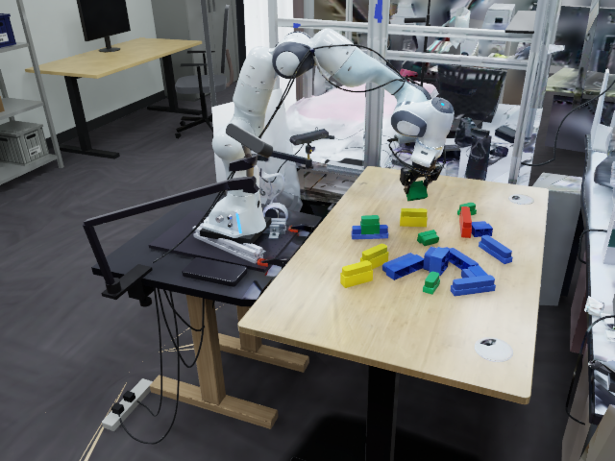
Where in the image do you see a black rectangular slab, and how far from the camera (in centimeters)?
(223, 271), 182.6 centimeters

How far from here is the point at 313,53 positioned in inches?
62.11

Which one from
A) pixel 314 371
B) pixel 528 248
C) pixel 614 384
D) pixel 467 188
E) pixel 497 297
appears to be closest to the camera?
pixel 614 384

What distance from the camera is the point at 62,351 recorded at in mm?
2606

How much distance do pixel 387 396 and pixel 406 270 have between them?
1.256 feet

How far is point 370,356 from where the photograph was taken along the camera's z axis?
1406 mm

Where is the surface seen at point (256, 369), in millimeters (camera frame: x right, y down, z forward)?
(-227, 612, 2466)

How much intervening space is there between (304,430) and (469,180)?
3.999 ft

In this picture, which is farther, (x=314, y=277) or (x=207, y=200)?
(x=207, y=200)

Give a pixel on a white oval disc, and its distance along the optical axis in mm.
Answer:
[501,353], 1399 mm

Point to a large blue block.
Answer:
[396,266]

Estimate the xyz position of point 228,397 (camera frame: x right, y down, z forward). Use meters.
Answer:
(-0.321, 0.676, 2.268)

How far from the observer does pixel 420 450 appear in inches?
81.18

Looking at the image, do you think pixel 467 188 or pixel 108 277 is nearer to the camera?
pixel 108 277

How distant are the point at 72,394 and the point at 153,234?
831 millimetres

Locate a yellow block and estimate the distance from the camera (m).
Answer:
(410, 217), 1.985 m

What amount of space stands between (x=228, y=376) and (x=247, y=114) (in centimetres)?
120.2

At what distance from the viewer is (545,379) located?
2364mm

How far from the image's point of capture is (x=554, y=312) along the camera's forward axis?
108.91 inches

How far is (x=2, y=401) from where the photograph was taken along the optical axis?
91.80 inches

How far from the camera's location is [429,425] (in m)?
2.163
